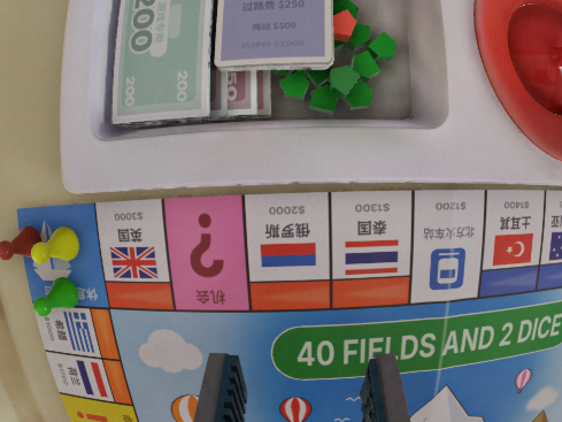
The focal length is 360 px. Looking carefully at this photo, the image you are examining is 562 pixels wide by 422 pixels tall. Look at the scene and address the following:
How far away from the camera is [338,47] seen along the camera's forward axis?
0.14 m

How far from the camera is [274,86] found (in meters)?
0.14

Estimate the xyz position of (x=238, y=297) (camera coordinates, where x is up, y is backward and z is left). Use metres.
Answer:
(-0.039, -0.159, 0.019)

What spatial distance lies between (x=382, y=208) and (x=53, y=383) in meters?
0.22

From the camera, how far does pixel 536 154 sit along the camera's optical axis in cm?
11.7

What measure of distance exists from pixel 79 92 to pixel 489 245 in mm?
190

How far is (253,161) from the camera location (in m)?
0.12

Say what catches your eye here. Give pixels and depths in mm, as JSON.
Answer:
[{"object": "red round plastic dish", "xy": [526, 15], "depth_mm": 123}, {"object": "green house", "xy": [292, 83], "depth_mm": 137}, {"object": "yellow pawn", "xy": [67, 243], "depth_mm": 153}]

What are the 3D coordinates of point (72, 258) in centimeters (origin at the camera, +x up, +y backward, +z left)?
(-2.2, -15.8, 10.4)

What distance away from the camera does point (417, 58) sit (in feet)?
0.44

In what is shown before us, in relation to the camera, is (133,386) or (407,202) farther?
(133,386)

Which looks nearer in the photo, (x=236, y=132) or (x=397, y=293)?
(x=236, y=132)

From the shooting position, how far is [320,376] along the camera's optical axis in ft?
0.53

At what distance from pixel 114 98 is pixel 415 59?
124mm

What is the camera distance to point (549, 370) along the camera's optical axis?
157 mm

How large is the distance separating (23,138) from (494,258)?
0.25 m

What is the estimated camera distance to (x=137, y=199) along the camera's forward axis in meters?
0.16
